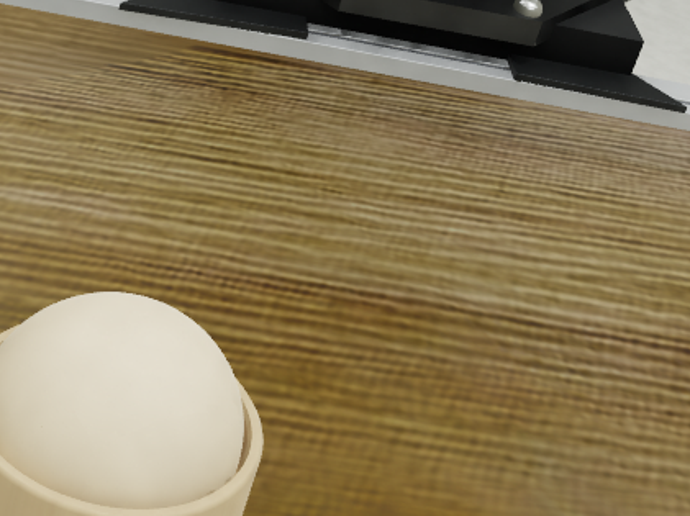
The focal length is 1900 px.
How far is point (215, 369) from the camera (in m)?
0.29
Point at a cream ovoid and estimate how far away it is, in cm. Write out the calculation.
Position in the image: (128, 411)
Edges: (83, 501), (150, 298)
Apparent span = sqrt((150 - 83)^2 + (501 - 298)^2) = 214 px
Actual span: about 3.3 cm
Distance from the camera = focal length * actual span / apparent span = 1900 * 3.3 / 214 = 29.3 cm
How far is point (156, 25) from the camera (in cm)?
56.7
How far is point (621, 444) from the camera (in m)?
0.42
